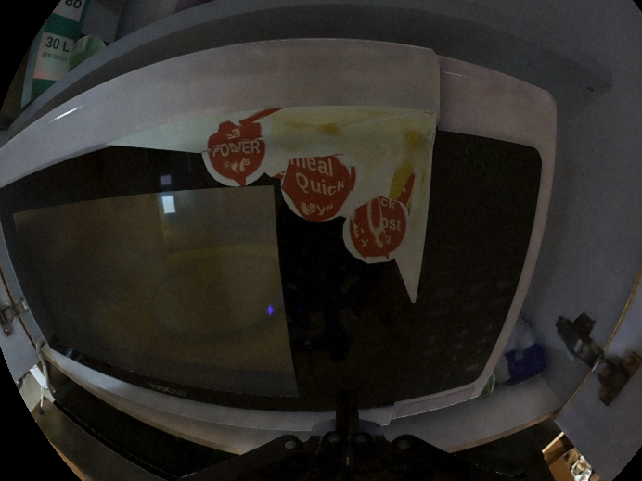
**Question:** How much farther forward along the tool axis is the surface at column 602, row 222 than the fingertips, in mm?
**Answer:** 28 mm ahead.

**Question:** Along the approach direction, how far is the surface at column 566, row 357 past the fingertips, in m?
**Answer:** 0.053 m ahead.

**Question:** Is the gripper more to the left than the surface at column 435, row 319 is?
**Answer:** Yep

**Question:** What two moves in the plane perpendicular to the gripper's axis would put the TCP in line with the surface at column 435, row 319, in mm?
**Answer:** To line the gripper up with the surface at column 435, row 319 in its own frame, it should move 54 mm to the right and 49 mm up.

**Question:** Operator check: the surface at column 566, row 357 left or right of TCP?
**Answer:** Looks like right.

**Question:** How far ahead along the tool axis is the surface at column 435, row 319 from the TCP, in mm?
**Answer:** 14 mm or so.

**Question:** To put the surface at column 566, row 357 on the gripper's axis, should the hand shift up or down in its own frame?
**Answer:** For pointing at the surface at column 566, row 357, the required vertical shift in gripper coordinates is down.

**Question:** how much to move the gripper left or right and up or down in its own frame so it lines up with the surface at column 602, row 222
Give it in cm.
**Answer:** Move 25.0 cm to the right and 11.1 cm up.

